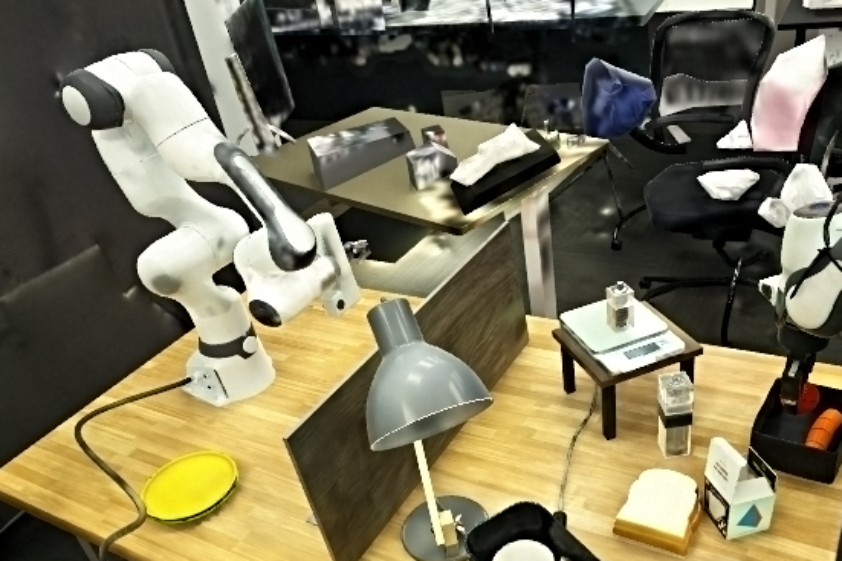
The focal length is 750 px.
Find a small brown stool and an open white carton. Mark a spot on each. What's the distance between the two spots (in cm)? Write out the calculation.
Small brown stool: pixel (691, 352), depth ≈ 131.8 cm
Open white carton: pixel (732, 496), depth ≈ 109.9 cm
Offset across the image ≈ 20.9 cm
Depth offset = 131.8 - 109.9 = 21.9 cm
Distance = sqrt(offset across the image^2 + depth offset^2) = sqrt(20.9^2 + 21.9^2) = 30.3 cm
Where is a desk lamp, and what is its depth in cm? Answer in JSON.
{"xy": [427, 375], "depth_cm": 82.4}
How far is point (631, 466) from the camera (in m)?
1.306
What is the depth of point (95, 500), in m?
1.439
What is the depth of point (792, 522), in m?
1.158
